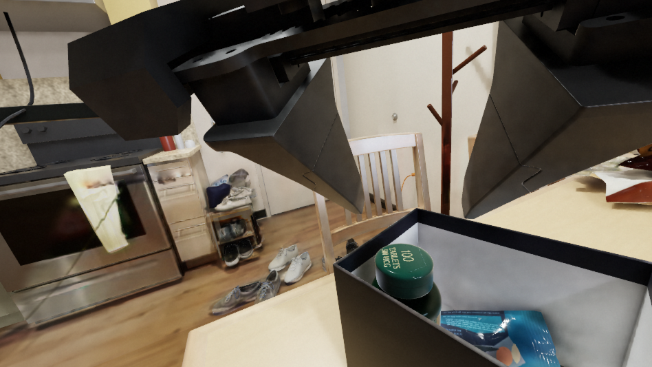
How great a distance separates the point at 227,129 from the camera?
72 millimetres

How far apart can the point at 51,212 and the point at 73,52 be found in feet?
6.169

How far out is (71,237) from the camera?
4.473ft

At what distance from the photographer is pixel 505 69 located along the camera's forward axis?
67 mm

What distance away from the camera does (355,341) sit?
171mm

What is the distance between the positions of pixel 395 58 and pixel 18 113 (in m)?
1.861

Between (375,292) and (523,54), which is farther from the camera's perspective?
(375,292)

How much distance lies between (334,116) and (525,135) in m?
0.064

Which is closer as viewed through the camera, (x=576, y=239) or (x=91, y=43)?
(x=91, y=43)

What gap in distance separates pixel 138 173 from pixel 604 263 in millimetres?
1802

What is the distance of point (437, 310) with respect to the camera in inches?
5.88

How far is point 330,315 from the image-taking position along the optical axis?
0.255 metres

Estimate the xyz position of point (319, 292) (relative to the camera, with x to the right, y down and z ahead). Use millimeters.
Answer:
(-6, 136, 289)

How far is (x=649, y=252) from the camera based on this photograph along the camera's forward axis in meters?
0.269

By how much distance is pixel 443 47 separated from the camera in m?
0.941

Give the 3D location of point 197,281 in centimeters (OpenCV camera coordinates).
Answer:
(-85.8, 65.9, 160.0)
